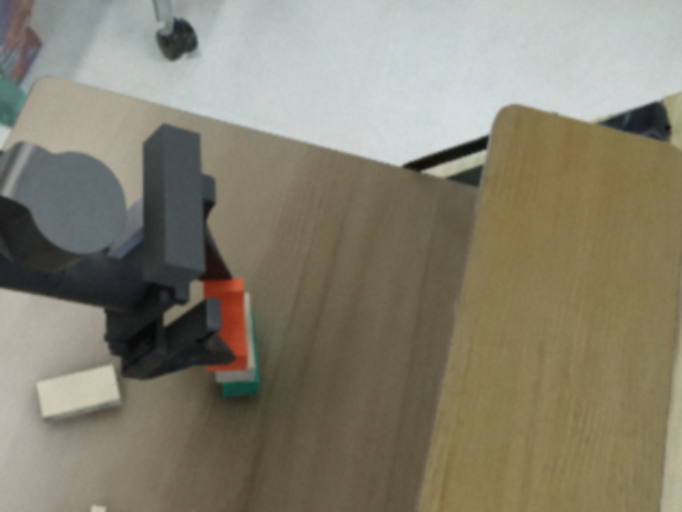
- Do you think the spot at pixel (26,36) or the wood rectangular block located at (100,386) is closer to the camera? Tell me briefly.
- the wood rectangular block located at (100,386)
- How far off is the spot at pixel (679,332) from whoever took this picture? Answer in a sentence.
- The camera is 0.759 m from the spot at pixel (679,332).
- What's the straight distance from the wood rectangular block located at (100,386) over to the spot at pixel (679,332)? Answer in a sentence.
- I'd say 0.422 m.
